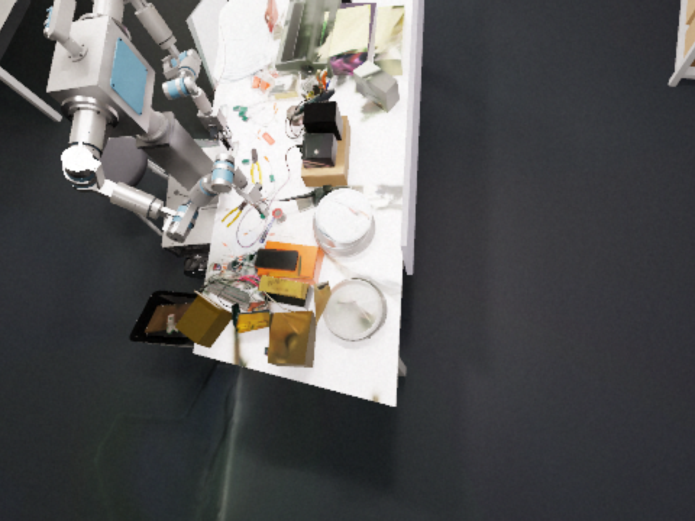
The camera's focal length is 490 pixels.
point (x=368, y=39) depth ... 2.01 metres.
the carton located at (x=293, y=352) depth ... 1.63 metres.
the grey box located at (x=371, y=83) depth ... 1.91 metres.
